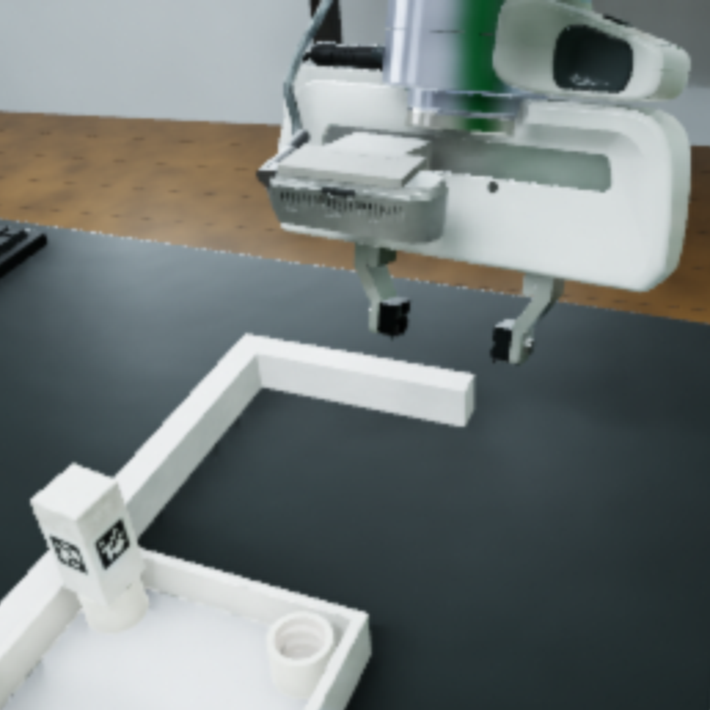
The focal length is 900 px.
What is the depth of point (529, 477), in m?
0.55
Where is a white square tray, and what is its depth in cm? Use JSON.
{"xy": [155, 692], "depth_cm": 44.1}
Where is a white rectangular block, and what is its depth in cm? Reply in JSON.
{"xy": [86, 529], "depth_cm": 42.3}
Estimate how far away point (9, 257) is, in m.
0.81
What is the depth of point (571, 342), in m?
0.66
